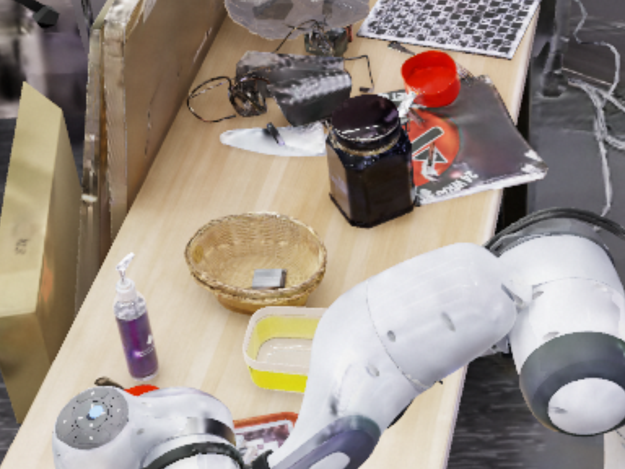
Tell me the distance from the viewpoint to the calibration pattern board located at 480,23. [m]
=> 2.63 m.
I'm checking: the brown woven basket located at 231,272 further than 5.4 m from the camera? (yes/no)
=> No.
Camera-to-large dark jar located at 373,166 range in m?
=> 2.16 m.
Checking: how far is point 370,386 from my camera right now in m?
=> 1.24 m.
